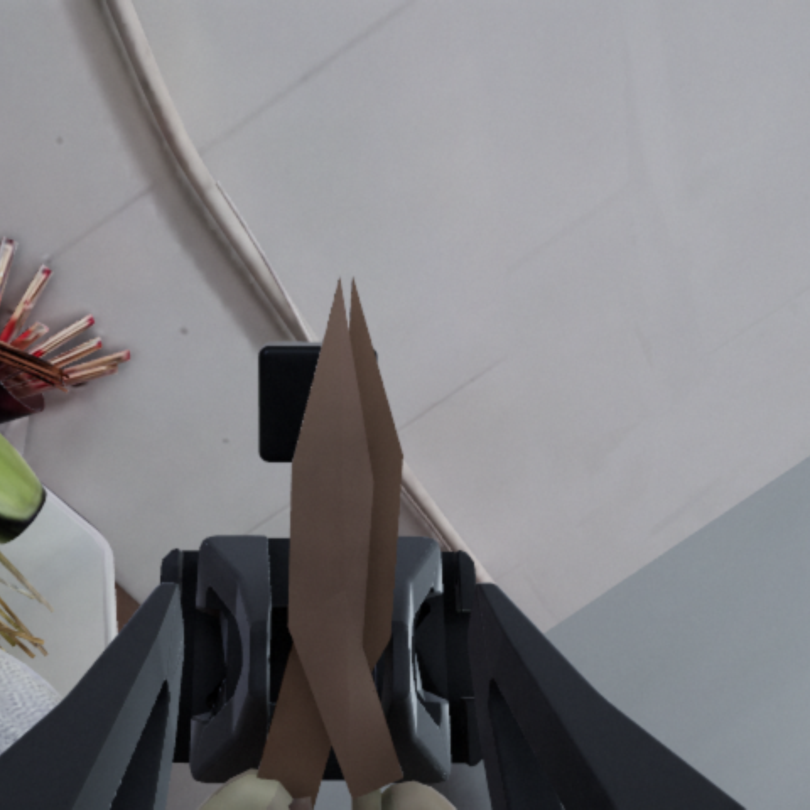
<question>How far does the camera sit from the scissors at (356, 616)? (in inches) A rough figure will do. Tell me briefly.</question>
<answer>Roughly 6 in from the viewpoint.</answer>
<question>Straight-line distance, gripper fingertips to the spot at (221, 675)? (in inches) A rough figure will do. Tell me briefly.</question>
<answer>approx 4 in</answer>
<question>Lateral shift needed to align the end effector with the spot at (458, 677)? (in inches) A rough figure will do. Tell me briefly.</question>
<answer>Best guess: 2 in to the right.</answer>
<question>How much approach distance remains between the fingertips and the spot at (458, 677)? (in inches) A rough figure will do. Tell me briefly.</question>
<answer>3 in from the fingertips.</answer>
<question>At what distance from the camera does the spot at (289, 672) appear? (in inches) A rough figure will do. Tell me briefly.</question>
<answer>Estimated at 6 in.</answer>
